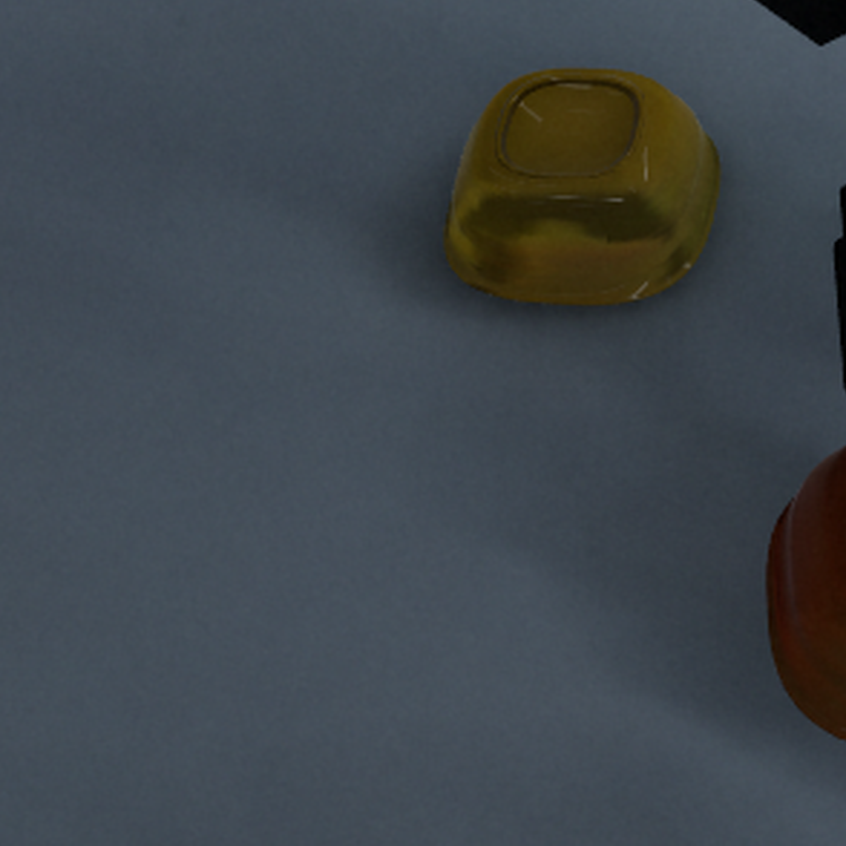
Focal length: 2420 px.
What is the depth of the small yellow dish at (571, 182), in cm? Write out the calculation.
Real span ≈ 9.5 cm
Edges: (455, 187), (719, 187)
Apparent span = 719 - 455 = 264 px
Distance from the camera = focal length * real span / apparent span = 2420 * 9.5 / 264 = 87.1 cm
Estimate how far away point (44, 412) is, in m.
0.879
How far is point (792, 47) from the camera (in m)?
0.899
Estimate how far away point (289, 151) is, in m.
0.928
